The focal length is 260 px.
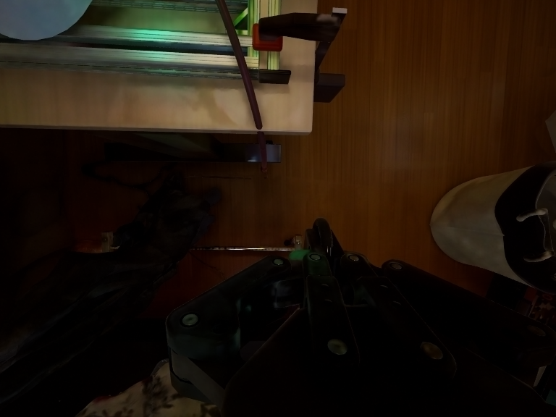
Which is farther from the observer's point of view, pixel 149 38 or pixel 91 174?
pixel 91 174

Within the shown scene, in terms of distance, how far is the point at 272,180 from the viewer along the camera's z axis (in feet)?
3.482

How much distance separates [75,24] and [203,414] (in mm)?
535

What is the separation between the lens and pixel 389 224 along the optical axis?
111.0cm

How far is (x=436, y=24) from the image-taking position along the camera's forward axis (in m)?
1.028

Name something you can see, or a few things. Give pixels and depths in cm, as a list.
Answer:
- black clothes hanger (319, 225): 15.0 cm
- clothes rack (294, 241): 101.2 cm
- dark grey garment (111, 300): 55.4 cm

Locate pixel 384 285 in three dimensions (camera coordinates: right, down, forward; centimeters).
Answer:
(3.9, 2.9, 9.6)

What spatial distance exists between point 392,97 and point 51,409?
1.454m

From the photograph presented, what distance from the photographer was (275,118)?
1.102 ft

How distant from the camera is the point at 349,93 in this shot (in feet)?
3.409

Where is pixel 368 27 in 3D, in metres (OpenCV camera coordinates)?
(0.355, -0.707, 1.015)

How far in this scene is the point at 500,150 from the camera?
1100mm

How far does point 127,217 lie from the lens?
1.046 meters

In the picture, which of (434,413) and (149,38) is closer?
(434,413)

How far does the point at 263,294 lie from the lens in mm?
127

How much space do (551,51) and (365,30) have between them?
2.571ft

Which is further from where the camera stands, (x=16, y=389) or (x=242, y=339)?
(x=16, y=389)

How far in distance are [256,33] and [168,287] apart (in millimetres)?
1052
